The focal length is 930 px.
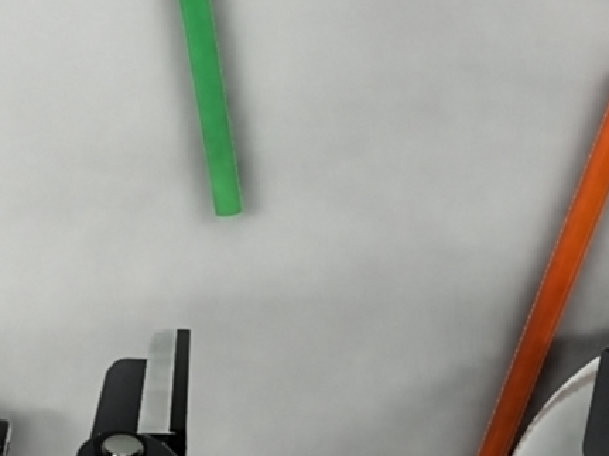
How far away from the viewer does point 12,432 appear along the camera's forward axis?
0.277 meters

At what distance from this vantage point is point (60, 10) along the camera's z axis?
23.6cm

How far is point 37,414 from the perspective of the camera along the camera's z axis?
0.906 feet

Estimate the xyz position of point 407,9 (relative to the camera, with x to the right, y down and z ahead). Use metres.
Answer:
(0.025, -0.055, 0.248)

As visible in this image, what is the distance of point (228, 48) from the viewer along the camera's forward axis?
0.245 meters

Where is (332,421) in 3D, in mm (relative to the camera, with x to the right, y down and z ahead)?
(8, 60, 288)

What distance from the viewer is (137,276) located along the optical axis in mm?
264

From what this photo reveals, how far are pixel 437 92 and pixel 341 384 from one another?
90mm

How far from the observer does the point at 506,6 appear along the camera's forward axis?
25.1 cm

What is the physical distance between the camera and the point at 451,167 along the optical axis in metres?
0.264

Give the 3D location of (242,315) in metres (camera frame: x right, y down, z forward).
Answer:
(-0.018, 0.026, 0.272)

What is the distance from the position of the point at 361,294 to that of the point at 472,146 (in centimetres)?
5.1

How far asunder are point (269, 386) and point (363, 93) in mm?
91

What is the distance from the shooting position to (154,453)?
0.112 meters

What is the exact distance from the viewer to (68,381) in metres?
0.273
